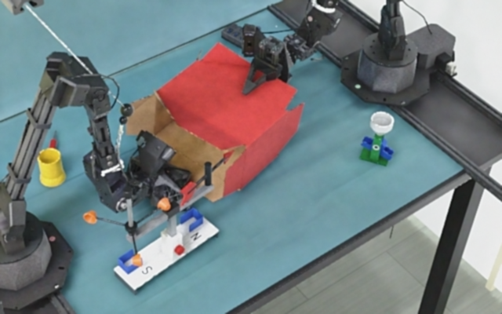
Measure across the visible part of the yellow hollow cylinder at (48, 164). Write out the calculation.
True size ~ 7.7 cm
Opposite edges: (45, 149), (54, 185)
Size in pixels = sqrt((54 - 45)**2 + (185 - 149)**2) = 37 px
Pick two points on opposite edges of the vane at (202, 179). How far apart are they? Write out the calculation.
True size ~ 13.5 cm
Opposite edges: (180, 206), (226, 152)
Size in pixels = sqrt((226 - 180)**2 + (206 - 152)**2) = 71 px
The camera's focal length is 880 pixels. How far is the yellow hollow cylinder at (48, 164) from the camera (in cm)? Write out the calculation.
Depth = focal length * true size / size in pixels = 880 * 7.7 / 37 = 183.1 cm
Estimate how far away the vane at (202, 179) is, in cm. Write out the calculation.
Depth = focal length * true size / size in pixels = 880 * 13.5 / 71 = 167.3 cm
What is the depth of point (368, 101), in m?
1.969
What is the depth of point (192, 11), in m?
2.111
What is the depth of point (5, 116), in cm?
192.3
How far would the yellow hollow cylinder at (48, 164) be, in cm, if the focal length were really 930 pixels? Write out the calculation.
Depth = focal length * true size / size in pixels = 930 * 7.7 / 37 = 193.5 cm
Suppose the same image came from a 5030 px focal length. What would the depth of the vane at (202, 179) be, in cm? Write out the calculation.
Depth = focal length * true size / size in pixels = 5030 * 13.5 / 71 = 956.4 cm
